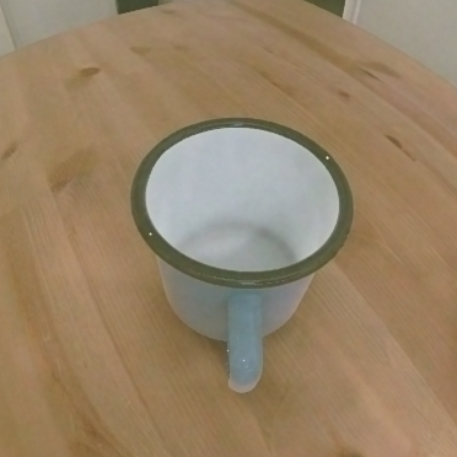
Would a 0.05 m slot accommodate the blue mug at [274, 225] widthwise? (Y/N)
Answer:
N
